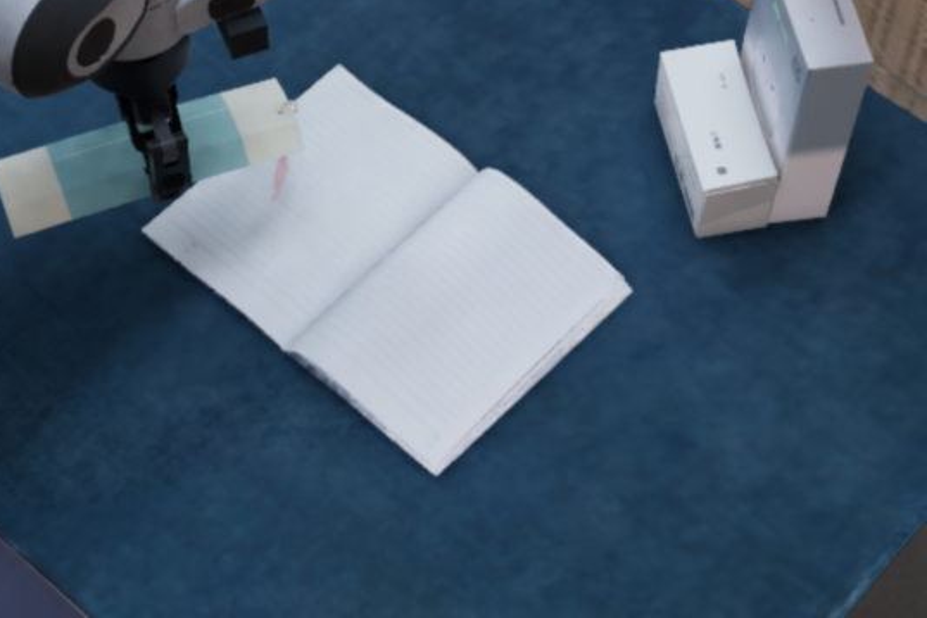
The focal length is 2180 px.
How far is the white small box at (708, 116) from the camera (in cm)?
163.8
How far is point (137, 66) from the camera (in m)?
1.370
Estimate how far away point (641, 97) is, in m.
1.685
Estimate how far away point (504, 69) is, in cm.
170.0
